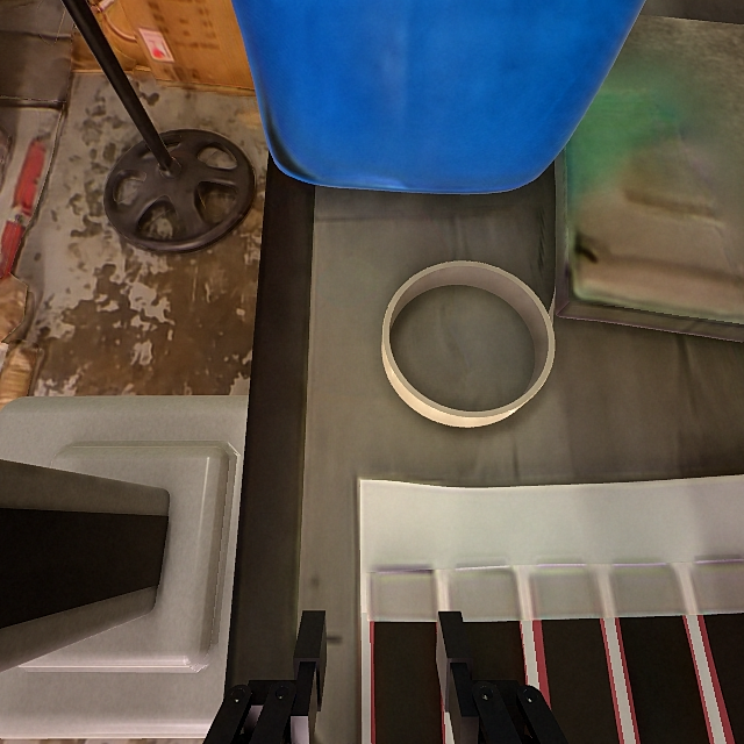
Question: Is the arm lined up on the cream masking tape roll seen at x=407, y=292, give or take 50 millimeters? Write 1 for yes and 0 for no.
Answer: 0

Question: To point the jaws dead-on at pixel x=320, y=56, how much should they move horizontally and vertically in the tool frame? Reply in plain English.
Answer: To line the gripper up with pixel x=320, y=56 in its own frame, it should move 24 millimeters left and 193 millimeters up.

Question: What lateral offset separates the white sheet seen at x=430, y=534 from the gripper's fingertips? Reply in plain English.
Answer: Maybe 23 millimeters right.

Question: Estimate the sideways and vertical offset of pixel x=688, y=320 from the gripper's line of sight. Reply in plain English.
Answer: Go 154 millimeters right and 85 millimeters up.

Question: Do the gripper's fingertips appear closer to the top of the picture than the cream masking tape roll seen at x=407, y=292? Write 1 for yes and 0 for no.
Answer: 0.

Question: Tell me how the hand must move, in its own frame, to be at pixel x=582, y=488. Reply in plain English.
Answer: 95 millimeters right, 10 millimeters up and 74 millimeters forward to get there.

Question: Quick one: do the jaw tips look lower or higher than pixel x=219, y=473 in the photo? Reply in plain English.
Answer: In the photo, the jaw tips appear lower than pixel x=219, y=473.

